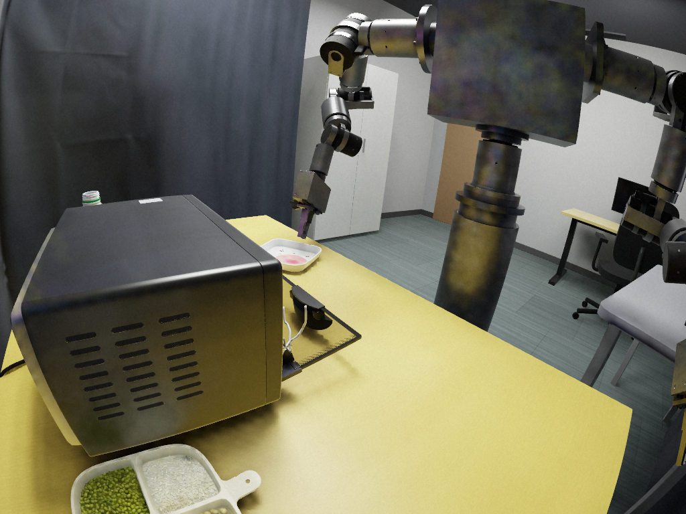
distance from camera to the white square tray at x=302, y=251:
854 millimeters
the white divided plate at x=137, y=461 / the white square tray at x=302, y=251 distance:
663 millimeters
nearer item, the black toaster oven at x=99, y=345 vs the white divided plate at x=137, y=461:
The black toaster oven
